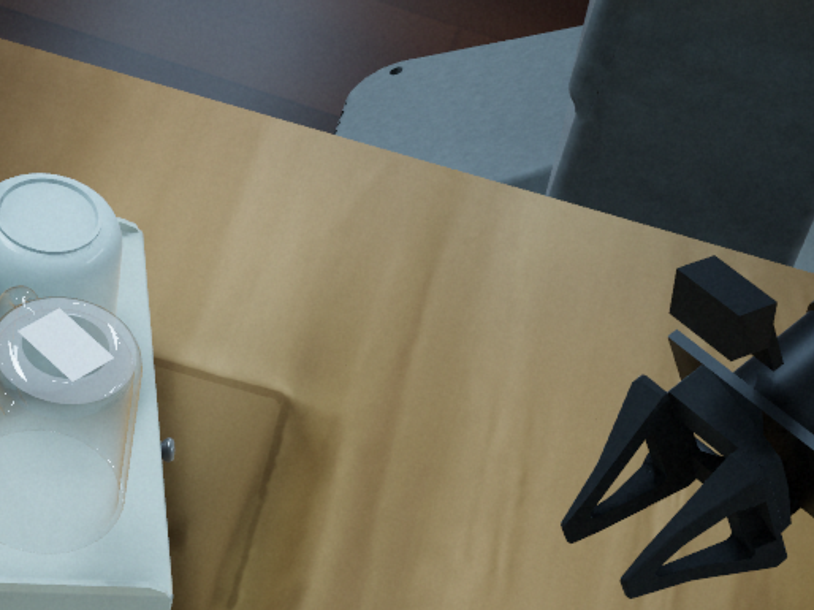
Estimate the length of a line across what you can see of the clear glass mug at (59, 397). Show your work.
Physical span ≈ 11.6 cm
Edge pixels: (28, 551), (79, 299)
Apparent span = sqrt((79 - 28)^2 + (551 - 299)^2) = 257 px
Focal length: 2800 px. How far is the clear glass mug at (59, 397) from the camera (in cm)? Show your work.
Depth = focal length * physical span / apparent span = 2800 * 11.6 / 257 = 126.4 cm
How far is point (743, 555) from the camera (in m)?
1.275
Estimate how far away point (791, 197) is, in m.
1.762
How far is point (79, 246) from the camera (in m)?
1.272
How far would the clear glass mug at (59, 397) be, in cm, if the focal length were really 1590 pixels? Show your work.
Depth = focal length * physical span / apparent span = 1590 * 11.6 / 257 = 71.8 cm
